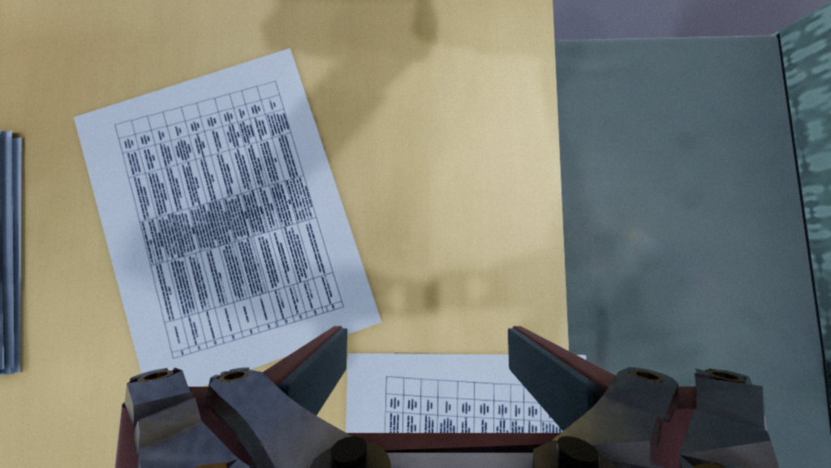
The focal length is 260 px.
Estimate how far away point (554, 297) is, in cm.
24.0
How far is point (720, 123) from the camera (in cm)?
56.5
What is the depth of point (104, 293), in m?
0.236
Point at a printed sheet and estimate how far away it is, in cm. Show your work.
Location: (208, 284)
Edges: (177, 84), (266, 363)
Apparent size = sqrt((266 - 177)**2 + (363 - 84)**2) = 293 px
Real size ~ 27.9 cm
Distance from the camera = focal length * real size / apparent size = 260 * 27.9 / 293 = 24.8 cm
